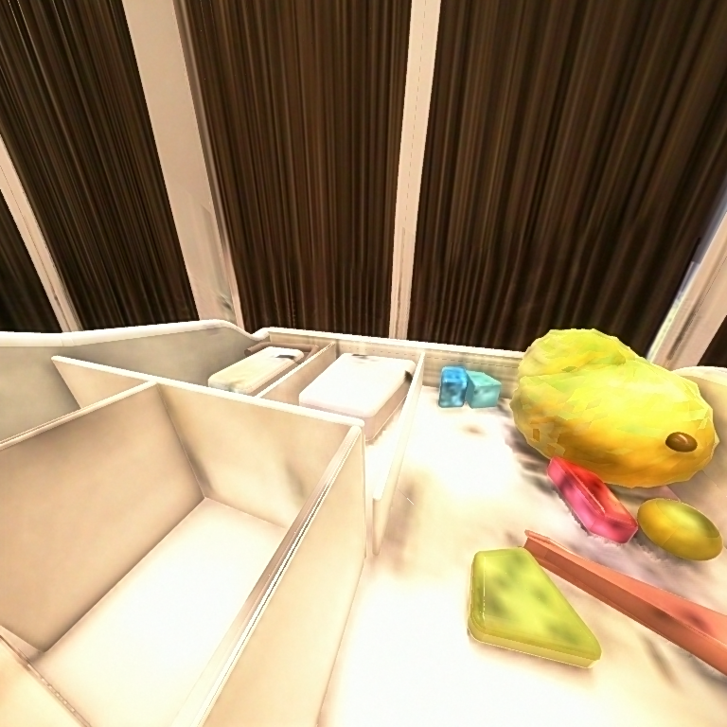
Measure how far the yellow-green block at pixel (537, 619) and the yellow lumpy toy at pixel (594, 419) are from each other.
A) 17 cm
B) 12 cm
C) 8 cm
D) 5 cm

D

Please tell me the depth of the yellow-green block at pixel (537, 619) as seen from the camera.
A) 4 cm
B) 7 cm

A

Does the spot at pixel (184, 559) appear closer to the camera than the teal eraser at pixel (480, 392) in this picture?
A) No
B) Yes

B

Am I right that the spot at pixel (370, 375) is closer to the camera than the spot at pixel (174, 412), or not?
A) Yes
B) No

B

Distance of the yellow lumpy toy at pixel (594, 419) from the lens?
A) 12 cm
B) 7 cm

B

